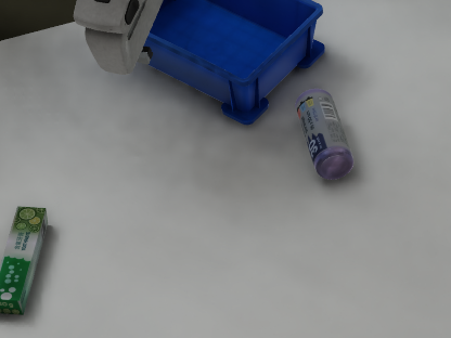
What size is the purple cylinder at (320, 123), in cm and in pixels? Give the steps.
Actual size ~ 11.9 cm
Edge pixels: (309, 89), (339, 178)
Size in pixels = sqrt((339 - 309)**2 + (178 - 89)**2) = 94 px
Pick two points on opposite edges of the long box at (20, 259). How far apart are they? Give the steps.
Actual size ~ 3.9 cm
Edge pixels: (3, 255), (36, 264)
Size in pixels = sqrt((36 - 3)**2 + (264 - 255)**2) = 34 px
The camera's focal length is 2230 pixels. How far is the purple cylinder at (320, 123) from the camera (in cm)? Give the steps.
Distance = focal length * actual size / size in pixels = 2230 * 11.9 / 94 = 282.3 cm
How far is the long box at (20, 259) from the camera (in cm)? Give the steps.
Distance = focal length * actual size / size in pixels = 2230 * 3.9 / 34 = 255.8 cm
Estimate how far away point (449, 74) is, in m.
2.763
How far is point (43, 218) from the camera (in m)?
2.591
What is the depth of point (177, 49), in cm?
269.9
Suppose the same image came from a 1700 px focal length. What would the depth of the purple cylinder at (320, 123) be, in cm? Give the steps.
Distance = focal length * actual size / size in pixels = 1700 * 11.9 / 94 = 215.2 cm
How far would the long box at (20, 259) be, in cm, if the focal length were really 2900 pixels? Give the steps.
Distance = focal length * actual size / size in pixels = 2900 * 3.9 / 34 = 332.6 cm
